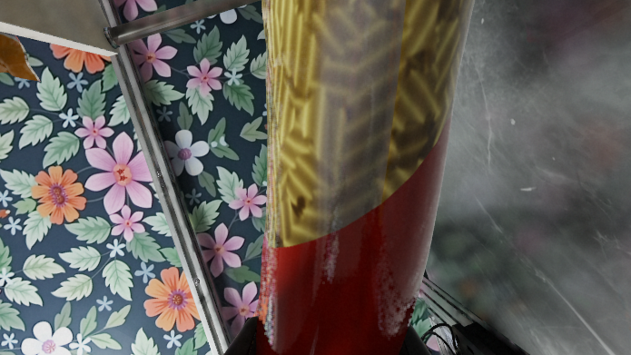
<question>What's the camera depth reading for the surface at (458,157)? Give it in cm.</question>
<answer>Roughly 35cm.</answer>
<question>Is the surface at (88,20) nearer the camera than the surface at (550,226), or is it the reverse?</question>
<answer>The surface at (550,226).</answer>
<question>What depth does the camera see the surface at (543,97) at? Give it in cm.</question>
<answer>Roughly 22cm.</answer>
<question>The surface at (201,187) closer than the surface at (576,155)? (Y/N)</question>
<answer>N.</answer>
